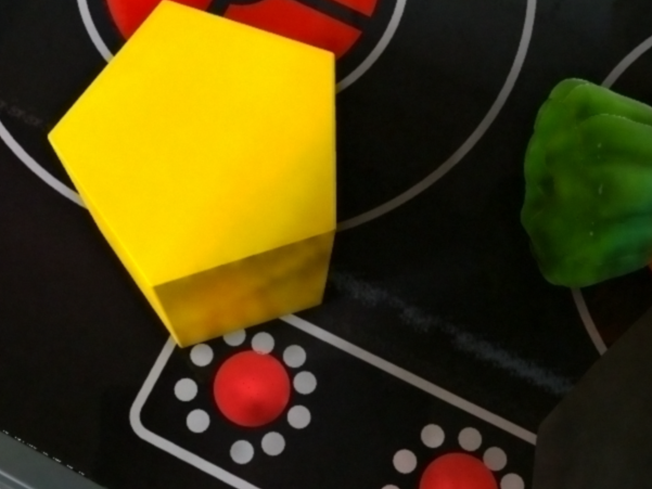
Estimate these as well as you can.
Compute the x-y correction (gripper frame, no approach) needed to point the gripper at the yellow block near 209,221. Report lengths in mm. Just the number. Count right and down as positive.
(-2, -15)
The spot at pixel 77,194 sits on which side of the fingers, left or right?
left
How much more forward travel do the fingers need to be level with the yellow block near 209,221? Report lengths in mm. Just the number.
38
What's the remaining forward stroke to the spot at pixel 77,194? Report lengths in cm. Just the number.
8.2
